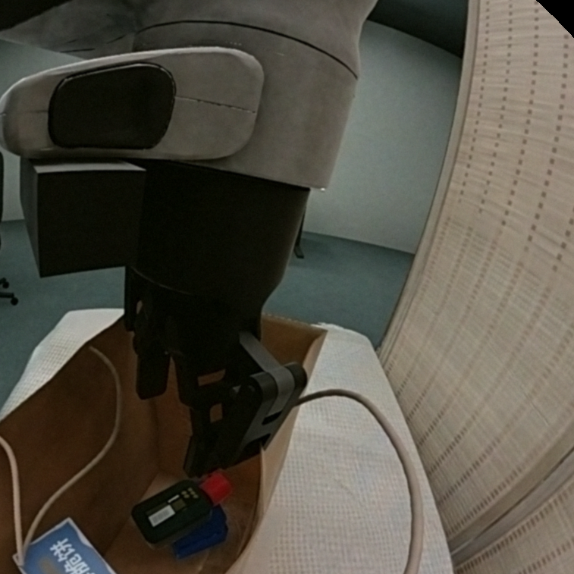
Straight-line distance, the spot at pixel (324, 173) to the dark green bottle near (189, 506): 305 mm.
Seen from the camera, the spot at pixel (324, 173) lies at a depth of 117 mm.
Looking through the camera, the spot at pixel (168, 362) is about 213 mm away.
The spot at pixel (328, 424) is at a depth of 527 mm.
